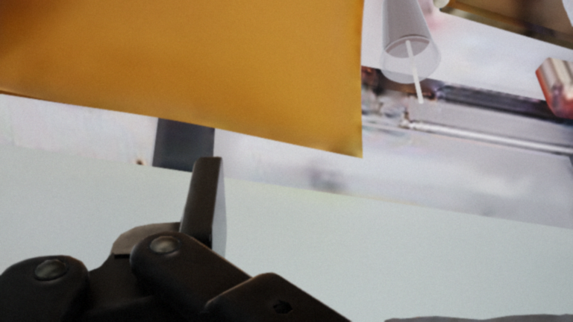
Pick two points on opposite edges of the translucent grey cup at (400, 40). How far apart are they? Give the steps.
Physical size ≈ 8.3 cm
Endpoints: (381, 40), (434, 40)
Size in the image = 434 - 381 = 53 px
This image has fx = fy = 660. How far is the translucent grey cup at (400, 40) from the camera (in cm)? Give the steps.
Distance = focal length · physical size / size in the image = 660 · 8.3 / 53 = 103.4 cm
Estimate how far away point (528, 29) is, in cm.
83.5
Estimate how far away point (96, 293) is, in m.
0.11
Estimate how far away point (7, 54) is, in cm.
67.7
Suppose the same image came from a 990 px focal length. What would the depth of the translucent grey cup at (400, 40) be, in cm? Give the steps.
Distance = focal length · physical size / size in the image = 990 · 8.3 / 53 = 155.0 cm
